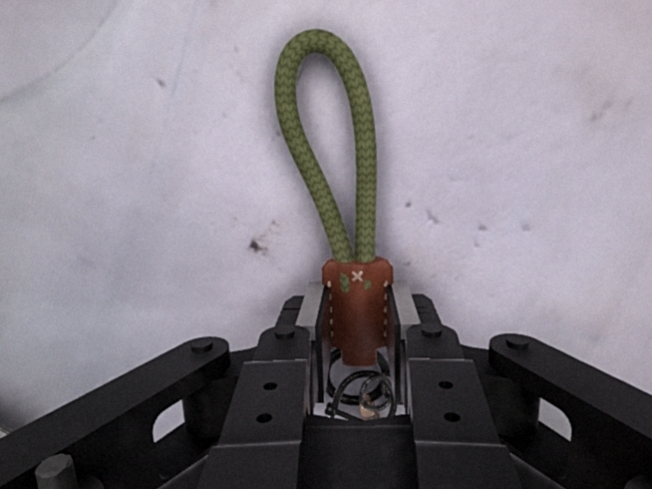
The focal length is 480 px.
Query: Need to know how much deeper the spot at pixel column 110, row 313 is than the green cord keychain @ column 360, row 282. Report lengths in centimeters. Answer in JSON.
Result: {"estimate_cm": 2.3}
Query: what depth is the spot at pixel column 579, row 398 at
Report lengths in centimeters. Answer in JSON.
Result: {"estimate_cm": 8.5}
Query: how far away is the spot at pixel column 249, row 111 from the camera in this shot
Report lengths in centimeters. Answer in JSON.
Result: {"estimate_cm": 14.7}
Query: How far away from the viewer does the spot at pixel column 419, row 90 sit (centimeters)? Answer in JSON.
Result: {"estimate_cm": 14.2}
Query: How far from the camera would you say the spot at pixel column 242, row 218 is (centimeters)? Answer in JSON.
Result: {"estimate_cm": 15.6}
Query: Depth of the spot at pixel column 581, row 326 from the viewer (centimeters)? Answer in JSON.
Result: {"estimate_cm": 15.8}
